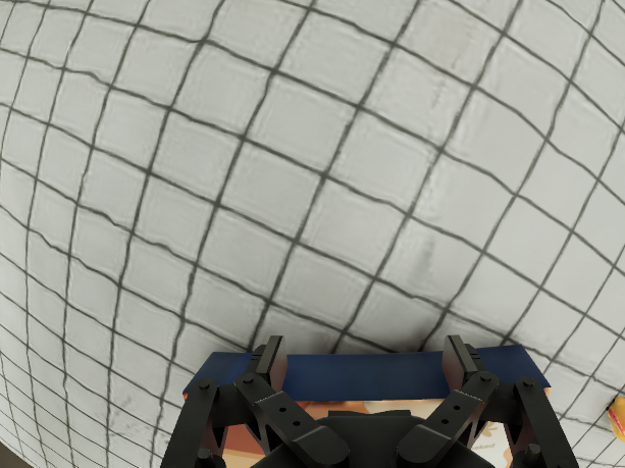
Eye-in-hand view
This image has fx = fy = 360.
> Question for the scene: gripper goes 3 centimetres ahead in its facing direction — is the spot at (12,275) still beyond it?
no
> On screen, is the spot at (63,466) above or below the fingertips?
below
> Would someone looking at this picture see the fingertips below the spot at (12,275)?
yes
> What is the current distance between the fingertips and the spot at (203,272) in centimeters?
10.1
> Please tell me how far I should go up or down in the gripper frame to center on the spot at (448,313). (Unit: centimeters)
up by 1.1
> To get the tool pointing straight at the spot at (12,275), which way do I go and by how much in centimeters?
left by 28.3; up by 3.4
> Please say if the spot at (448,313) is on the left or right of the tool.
right
